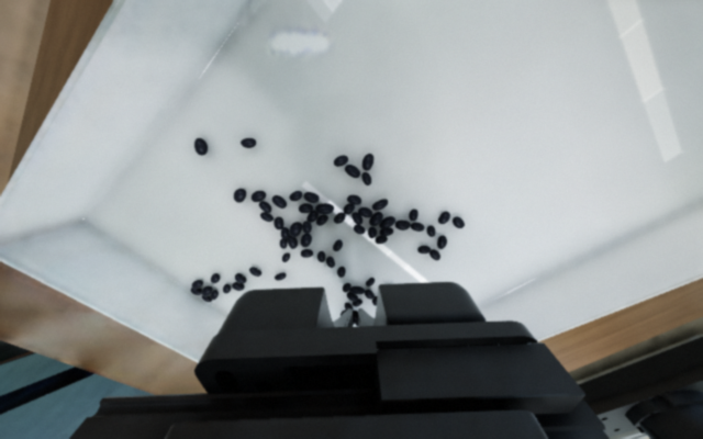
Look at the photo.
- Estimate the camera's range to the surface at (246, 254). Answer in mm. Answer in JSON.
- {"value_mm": 150}
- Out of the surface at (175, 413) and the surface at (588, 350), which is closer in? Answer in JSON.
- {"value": "surface at (175, 413)"}
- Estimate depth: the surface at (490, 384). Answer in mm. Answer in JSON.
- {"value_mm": 33}
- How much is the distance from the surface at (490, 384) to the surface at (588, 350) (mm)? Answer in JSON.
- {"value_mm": 288}
